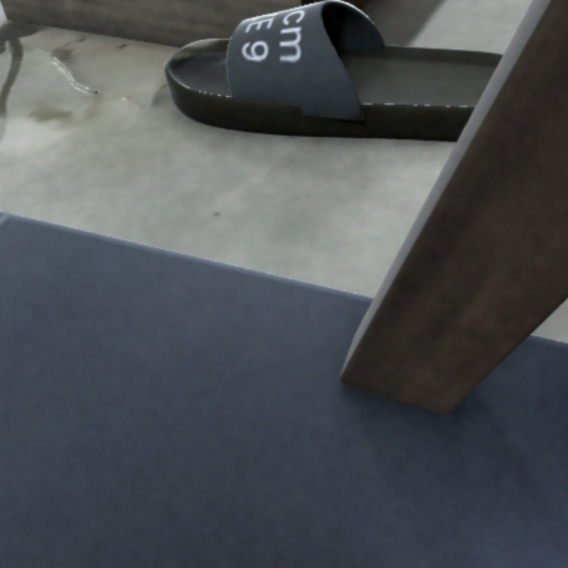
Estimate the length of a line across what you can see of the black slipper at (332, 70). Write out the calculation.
Real size ≈ 9.5 cm
Edges: (331, 136), (335, 0)
Size in pixels = sqrt((335 - 331)^2 + (136 - 0)^2) = 136 px
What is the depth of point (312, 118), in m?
0.389
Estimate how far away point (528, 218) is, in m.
0.149
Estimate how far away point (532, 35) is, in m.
0.120
